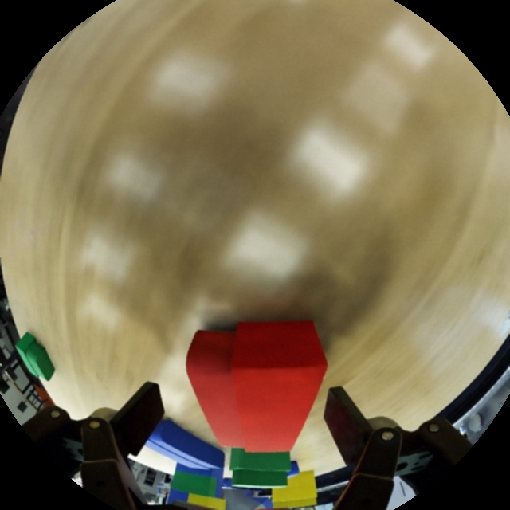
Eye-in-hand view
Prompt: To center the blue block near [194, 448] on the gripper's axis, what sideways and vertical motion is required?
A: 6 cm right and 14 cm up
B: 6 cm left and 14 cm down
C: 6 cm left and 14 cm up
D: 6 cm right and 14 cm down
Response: B

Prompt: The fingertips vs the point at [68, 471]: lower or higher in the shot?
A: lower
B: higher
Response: B

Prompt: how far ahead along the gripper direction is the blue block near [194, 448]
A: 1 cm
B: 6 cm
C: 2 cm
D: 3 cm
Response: B

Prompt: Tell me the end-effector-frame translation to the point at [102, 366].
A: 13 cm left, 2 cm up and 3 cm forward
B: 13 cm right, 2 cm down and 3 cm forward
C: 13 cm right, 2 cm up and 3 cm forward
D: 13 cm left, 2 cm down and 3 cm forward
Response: D

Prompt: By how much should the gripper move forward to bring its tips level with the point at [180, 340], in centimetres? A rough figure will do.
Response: 1 cm.

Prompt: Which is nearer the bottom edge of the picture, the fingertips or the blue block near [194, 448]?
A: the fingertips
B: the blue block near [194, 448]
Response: B

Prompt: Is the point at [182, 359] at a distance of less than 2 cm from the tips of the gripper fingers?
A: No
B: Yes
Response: A

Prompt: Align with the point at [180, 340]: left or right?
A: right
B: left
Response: B

